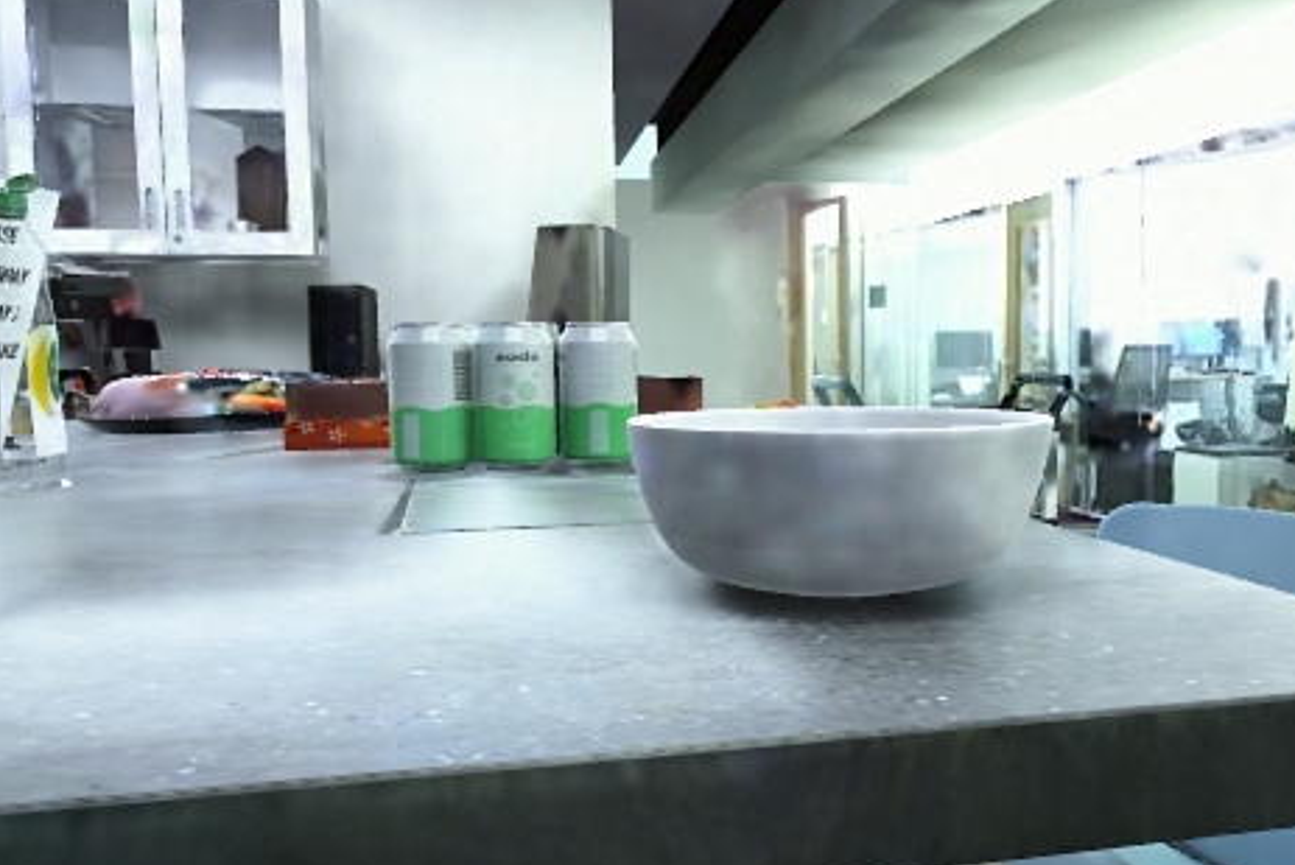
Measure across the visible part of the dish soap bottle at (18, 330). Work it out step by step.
Physical size ≈ 20.2 cm
Opposite edges: (16, 215), (21, 492)
Apparent size = √((21 − 16)² + (492 − 215)²) = 277 px
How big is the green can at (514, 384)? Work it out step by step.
Physical size ≈ 12.0 cm
Opposite edges: (514, 321), (514, 470)
Apparent size = 470 − 321 = 149 px
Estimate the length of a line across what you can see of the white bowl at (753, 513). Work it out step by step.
Physical size ≈ 14.5 cm
Opposite edges: (646, 501), (1034, 501)
Apparent size = 1034 − 646 = 388 px
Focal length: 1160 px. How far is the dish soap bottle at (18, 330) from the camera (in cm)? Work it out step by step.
Distance from the camera = focal length × physical size ÷ apparent size = 1160 × 20.2 ÷ 277 = 84.6 cm
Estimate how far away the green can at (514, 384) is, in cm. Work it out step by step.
Distance from the camera = focal length × physical size ÷ apparent size = 1160 × 12.0 ÷ 149 = 93.4 cm
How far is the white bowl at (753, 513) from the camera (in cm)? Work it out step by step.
Distance from the camera = focal length × physical size ÷ apparent size = 1160 × 14.5 ÷ 388 = 43.4 cm
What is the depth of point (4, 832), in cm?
24.7
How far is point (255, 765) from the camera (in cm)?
27.0
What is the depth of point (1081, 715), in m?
0.304
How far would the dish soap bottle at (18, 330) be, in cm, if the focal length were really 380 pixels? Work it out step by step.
Distance from the camera = focal length × physical size ÷ apparent size = 380 × 20.2 ÷ 277 = 27.7 cm
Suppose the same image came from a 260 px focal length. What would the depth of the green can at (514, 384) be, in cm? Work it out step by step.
Distance from the camera = focal length × physical size ÷ apparent size = 260 × 12.0 ÷ 149 = 20.9 cm
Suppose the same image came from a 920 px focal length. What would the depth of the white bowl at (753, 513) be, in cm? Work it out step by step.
Distance from the camera = focal length × physical size ÷ apparent size = 920 × 14.5 ÷ 388 = 34.4 cm
